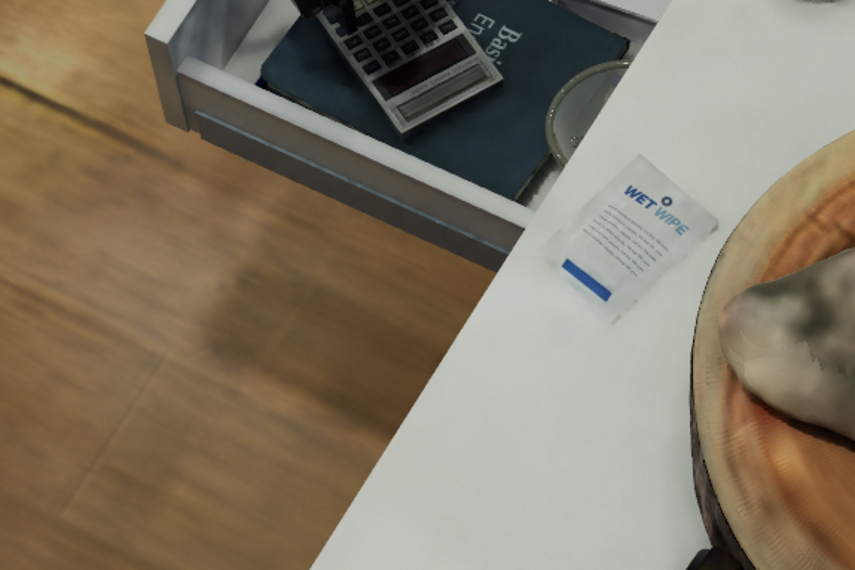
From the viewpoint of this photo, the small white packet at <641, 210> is 8 feet away.
